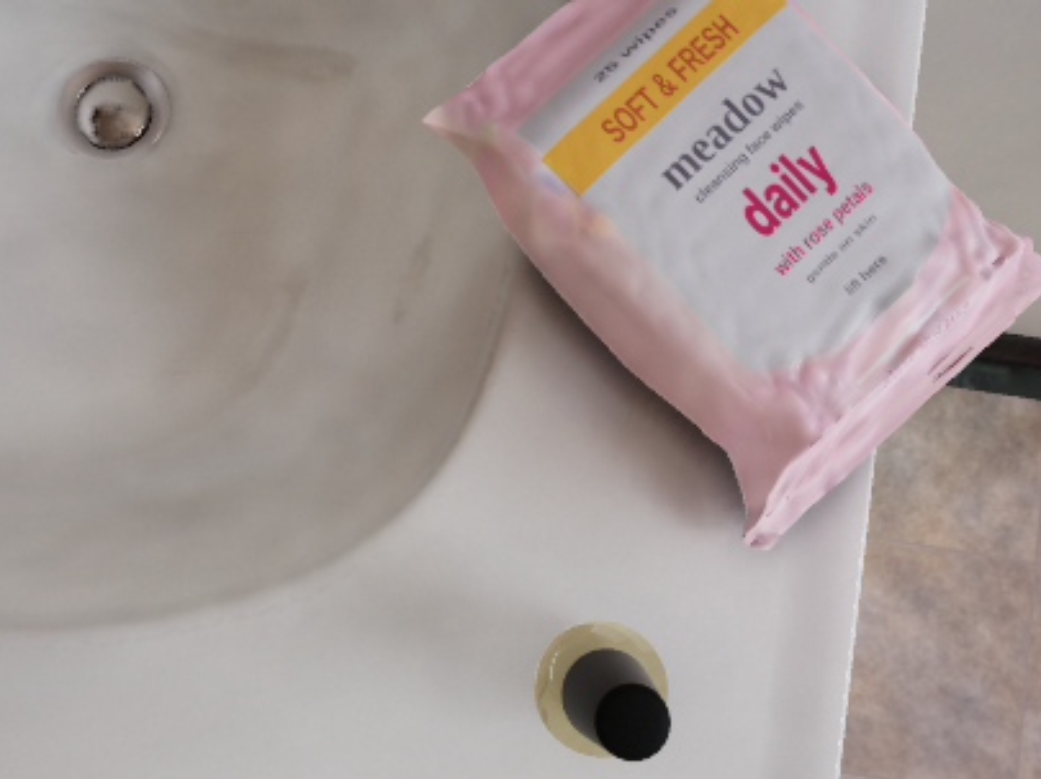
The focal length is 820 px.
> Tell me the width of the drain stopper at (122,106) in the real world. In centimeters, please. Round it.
4 cm.
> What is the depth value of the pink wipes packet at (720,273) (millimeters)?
203 mm.
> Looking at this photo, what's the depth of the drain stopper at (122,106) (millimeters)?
387 mm.
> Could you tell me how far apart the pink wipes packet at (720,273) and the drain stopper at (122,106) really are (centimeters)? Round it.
32 cm.
